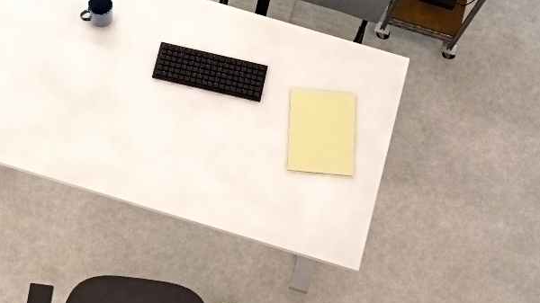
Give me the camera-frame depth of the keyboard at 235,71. 3.20 metres
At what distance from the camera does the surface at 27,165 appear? 3.03 metres
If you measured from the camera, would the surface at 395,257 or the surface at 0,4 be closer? the surface at 0,4
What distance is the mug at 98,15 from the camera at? 3.13 metres
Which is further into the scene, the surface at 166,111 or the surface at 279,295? the surface at 279,295
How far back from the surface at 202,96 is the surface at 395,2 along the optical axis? 0.67 metres
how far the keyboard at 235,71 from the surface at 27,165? 0.73 metres
